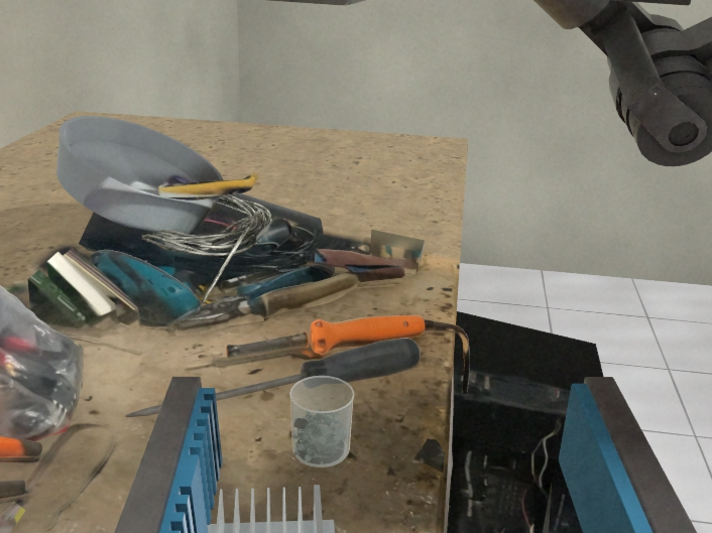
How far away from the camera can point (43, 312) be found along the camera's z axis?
2.422ft

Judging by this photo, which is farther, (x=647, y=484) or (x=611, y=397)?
(x=611, y=397)

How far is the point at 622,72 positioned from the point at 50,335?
502 mm

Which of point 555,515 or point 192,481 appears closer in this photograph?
point 192,481

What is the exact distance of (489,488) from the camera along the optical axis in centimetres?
148.6

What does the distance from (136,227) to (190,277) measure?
0.244 ft

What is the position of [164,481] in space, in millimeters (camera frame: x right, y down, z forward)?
(-33, 37, 134)

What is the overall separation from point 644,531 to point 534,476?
1.441 meters

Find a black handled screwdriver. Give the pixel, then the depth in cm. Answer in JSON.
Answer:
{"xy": [380, 364], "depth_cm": 66.1}

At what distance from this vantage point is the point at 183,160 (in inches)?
36.46

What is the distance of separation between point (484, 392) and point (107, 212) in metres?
1.067

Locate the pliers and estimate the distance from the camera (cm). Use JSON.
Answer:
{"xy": [261, 294], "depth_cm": 78.8}

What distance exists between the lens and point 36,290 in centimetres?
72.9

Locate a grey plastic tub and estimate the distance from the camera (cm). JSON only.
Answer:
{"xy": [186, 189], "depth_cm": 78.6}

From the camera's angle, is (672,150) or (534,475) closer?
(672,150)

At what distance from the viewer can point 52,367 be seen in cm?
62.1

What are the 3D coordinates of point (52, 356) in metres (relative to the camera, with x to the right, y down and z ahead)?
(-0.246, 0.073, 0.631)

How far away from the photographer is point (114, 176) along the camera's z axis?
831mm

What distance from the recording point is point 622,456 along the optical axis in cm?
14.1

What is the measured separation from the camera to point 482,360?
1777mm
